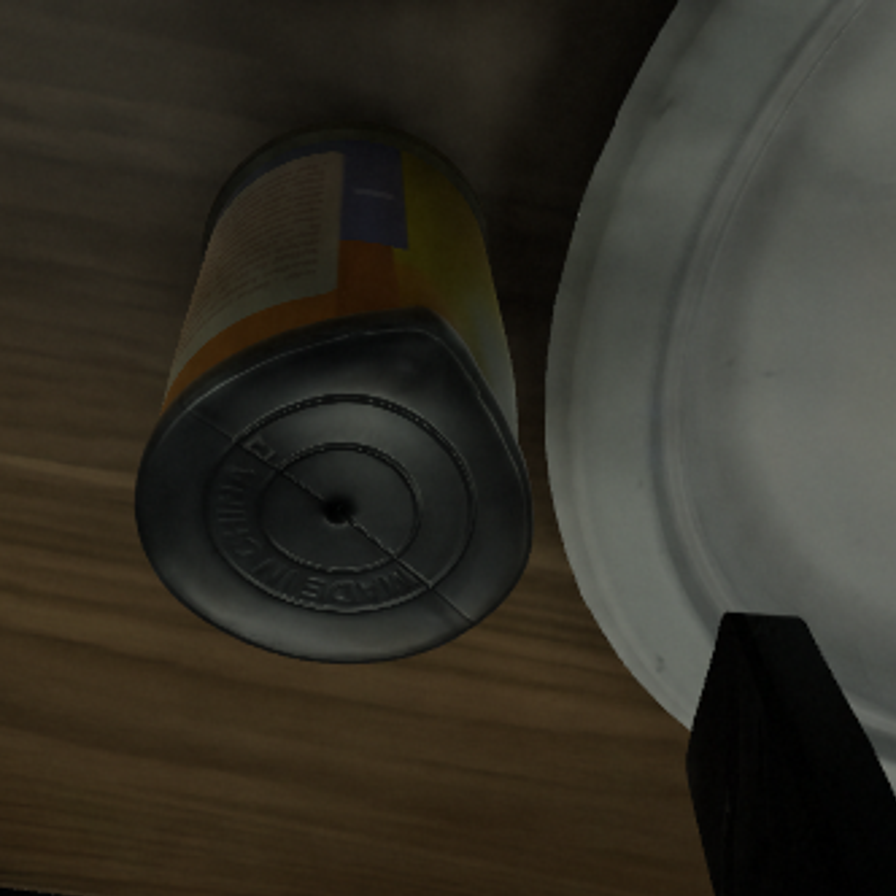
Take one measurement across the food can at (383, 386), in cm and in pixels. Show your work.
True size ≈ 4.1 cm
Endpoints: (156, 422), (512, 367)
Apparent size = sqrt((512 - 156)^2 + (422 - 367)^2) = 360 px
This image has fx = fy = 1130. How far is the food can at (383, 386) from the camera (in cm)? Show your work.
Distance = focal length * true size / apparent size = 1130 * 4.1 / 360 = 12.9 cm
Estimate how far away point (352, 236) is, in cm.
13.2
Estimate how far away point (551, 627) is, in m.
0.221
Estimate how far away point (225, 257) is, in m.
0.140
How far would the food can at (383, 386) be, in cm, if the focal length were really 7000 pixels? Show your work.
Distance = focal length * true size / apparent size = 7000 * 4.1 / 360 = 79.7 cm
